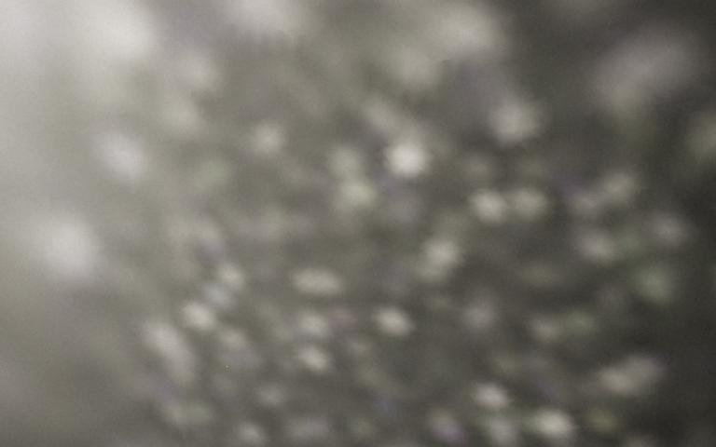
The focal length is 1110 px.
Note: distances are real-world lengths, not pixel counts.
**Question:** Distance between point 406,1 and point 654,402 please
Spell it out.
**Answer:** five feet

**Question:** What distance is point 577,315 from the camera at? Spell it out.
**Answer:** eleven feet

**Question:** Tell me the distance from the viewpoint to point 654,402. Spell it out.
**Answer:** eleven feet

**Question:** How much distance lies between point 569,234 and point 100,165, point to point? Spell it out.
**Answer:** five feet

